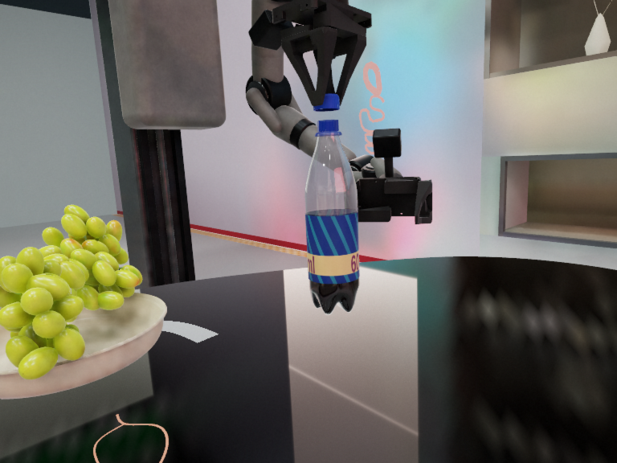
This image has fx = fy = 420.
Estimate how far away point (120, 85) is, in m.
0.700
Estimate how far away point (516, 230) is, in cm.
166.6
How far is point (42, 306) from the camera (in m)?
0.310
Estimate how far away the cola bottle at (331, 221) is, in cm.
48.9
